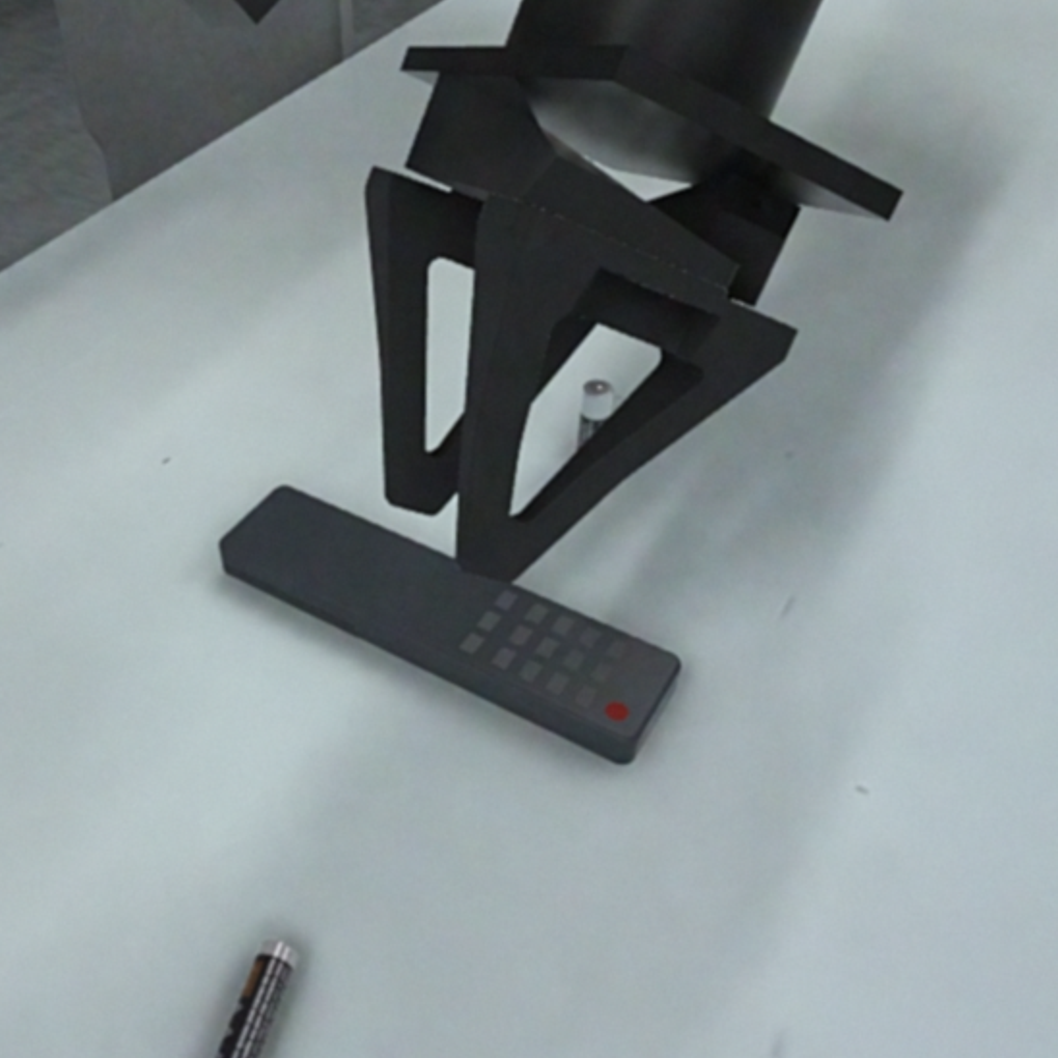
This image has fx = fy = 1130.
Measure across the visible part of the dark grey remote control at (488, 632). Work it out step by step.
Physical size ≈ 15.1 cm
Endpoints: (247, 515), (660, 716)
Size in pixels = √((660 − 247)² + (716 − 515)²) = 459 px
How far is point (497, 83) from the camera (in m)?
0.221
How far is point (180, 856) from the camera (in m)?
0.307
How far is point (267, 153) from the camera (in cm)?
61.3
